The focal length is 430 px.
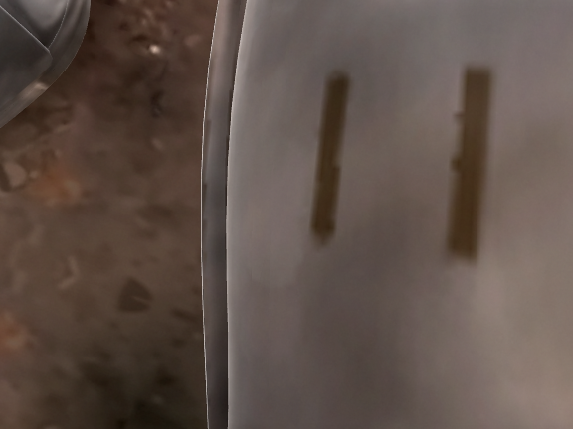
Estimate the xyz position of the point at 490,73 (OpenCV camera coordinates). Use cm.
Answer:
(2.3, -1.6, 4.8)

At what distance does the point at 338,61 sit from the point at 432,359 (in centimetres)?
3.7

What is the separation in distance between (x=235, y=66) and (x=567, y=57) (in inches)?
2.12

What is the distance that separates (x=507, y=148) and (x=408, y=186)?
11mm

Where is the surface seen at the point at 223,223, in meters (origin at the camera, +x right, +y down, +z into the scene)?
(-0.012, 0.002, 0.078)

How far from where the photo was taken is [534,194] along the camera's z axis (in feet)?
0.15

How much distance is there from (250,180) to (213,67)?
30 millimetres

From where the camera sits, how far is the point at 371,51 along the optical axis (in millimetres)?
53

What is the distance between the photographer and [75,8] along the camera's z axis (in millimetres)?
179

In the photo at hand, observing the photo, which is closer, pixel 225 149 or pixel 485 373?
pixel 485 373

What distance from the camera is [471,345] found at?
0.144 feet

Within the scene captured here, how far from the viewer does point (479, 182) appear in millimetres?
47

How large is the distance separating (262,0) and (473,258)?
5.0 cm

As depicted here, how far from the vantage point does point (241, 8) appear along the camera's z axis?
8.1 centimetres

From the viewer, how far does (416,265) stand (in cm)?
4.7

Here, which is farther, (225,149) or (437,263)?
(225,149)

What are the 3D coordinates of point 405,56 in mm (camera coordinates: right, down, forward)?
(14, -19, 51)

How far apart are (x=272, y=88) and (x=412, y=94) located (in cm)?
2.0

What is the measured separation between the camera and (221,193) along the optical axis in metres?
0.08

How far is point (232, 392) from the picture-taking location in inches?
2.51
